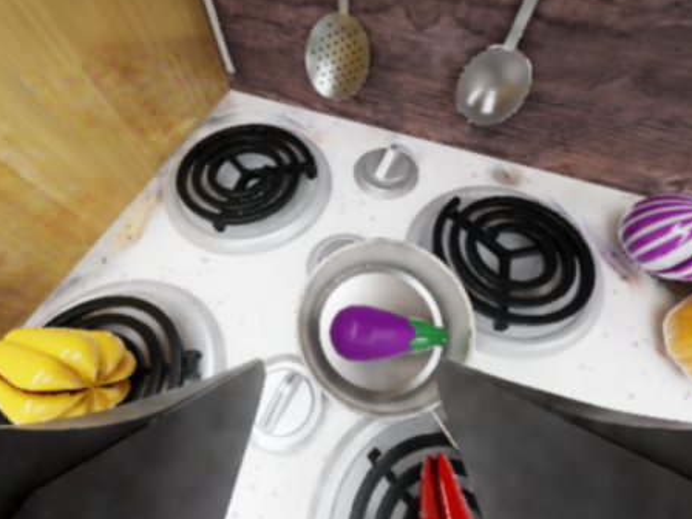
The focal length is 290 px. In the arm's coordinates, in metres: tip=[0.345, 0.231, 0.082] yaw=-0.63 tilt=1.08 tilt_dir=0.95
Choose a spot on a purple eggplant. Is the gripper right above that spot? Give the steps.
Purple eggplant: at (385, 332)
Spot straight below the gripper: (348, 381)
Error right in the image ~ 0.019 m
Error up in the image ~ 0.021 m
Image right, in the arm's axes = (cos(yaw), sin(yaw)) = (cos(-0.63), sin(-0.63)) = (0.808, -0.589)
Image up, in the arm's axes = (-sin(yaw), cos(yaw)) = (0.589, 0.808)
Move = error right * image right + error up * image up = 0.019 * (0.808, -0.589) + 0.021 * (0.589, 0.808) = (0.028, 0.006) m
Goal = tip + move = (0.345, 0.231) + (0.028, 0.006) = (0.373, 0.237) m
Length of the move = sqrt(0.028**2 + 0.006**2) = 0.029 m
Lined up (within 0.02 m)? 0.029 >= 0.02, so no
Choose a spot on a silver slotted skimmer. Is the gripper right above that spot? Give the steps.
Silver slotted skimmer: at (334, 65)
Spot straight below the gripper: (348, 381)
Error right in the image ~ -0.010 m
Error up in the image ~ 0.235 m
Image right, in the arm's axes = (cos(yaw), sin(yaw)) = (cos(-0.63), sin(-0.63)) = (0.808, -0.589)
Image up, in the arm's axes = (-sin(yaw), cos(yaw)) = (0.589, 0.808)
Move = error right * image right + error up * image up = -0.010 * (0.808, -0.589) + 0.235 * (0.589, 0.808) = (0.130, 0.196) m
Goal = tip + move = (0.345, 0.231) + (0.130, 0.196) = (0.475, 0.427) m
Length of the move = sqrt(0.130**2 + 0.196**2) = 0.235 m
Lined up (within 0.02 m)? 0.235 >= 0.02, so no
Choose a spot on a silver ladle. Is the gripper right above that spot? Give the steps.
Silver ladle: at (485, 74)
Spot straight below the gripper: (348, 381)
Error right in the image ~ 0.096 m
Error up in the image ~ 0.198 m
Image right, in the arm's axes = (cos(yaw), sin(yaw)) = (cos(-0.63), sin(-0.63)) = (0.808, -0.589)
Image up, in the arm's axes = (-sin(yaw), cos(yaw)) = (0.589, 0.808)
Move = error right * image right + error up * image up = 0.096 * (0.808, -0.589) + 0.198 * (0.589, 0.808) = (0.194, 0.103) m
Goal = tip + move = (0.345, 0.231) + (0.194, 0.103) = (0.539, 0.334) m
Length of the move = sqrt(0.194**2 + 0.103**2) = 0.220 m
Lined up (within 0.02 m)? 0.220 >= 0.02, so no
